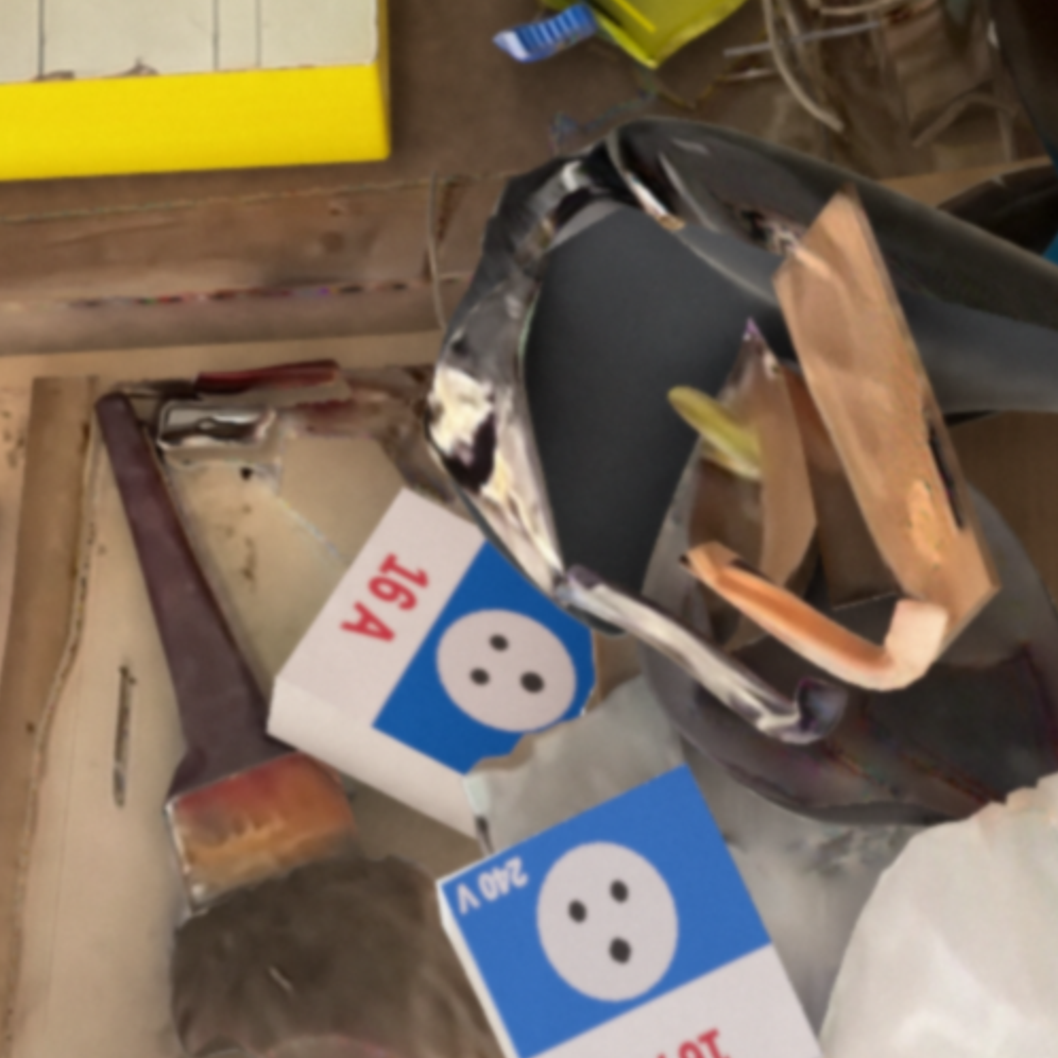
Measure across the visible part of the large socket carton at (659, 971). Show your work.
Real size ≈ 6.9 cm
Edges: (501, 1046), (762, 923)
Size in pixels = √((762 - 501)² + (1046 - 923)²) = 289 px
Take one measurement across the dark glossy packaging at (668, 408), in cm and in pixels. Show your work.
Real size ≈ 15.5 cm
Edges: (458, 303), (1053, 601)
Size in pixels = √((1053 - 458)² + (601 - 303)²) = 665 px
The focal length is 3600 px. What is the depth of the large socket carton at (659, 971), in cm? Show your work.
Distance from the camera = focal length · real size / size in pixels = 3600 · 6.9 / 289 = 86.0 cm
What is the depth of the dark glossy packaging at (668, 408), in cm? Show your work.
Distance from the camera = focal length · real size / size in pixels = 3600 · 15.5 / 665 = 83.9 cm
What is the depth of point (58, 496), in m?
1.075
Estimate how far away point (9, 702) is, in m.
1.048
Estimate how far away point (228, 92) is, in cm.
104.7
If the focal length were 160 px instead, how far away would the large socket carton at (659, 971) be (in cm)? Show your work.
Distance from the camera = focal length · real size / size in pixels = 160 · 6.9 / 289 = 3.8 cm
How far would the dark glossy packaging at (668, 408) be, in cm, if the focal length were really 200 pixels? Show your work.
Distance from the camera = focal length · real size / size in pixels = 200 · 15.5 / 665 = 4.7 cm
